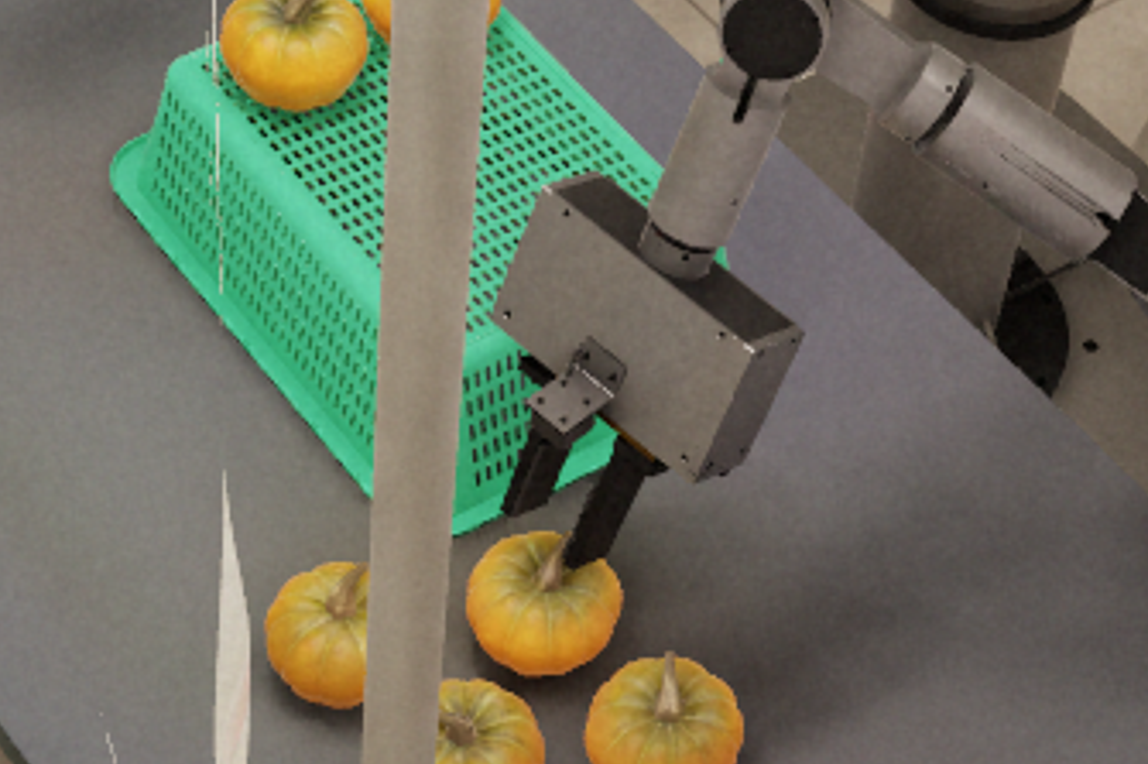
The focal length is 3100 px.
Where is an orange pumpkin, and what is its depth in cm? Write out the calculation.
Position in the image: (580, 611)
Edge pixels: (490, 552), (596, 657)
Size in the image = sqrt((596 - 490)^2 + (657 - 552)^2) = 149 px
True size ≈ 7.8 cm
Distance = focal length * true size / size in the image = 3100 * 7.8 / 149 = 162.3 cm
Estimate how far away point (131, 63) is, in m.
1.89
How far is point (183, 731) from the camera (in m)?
1.58
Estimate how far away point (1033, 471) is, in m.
1.76
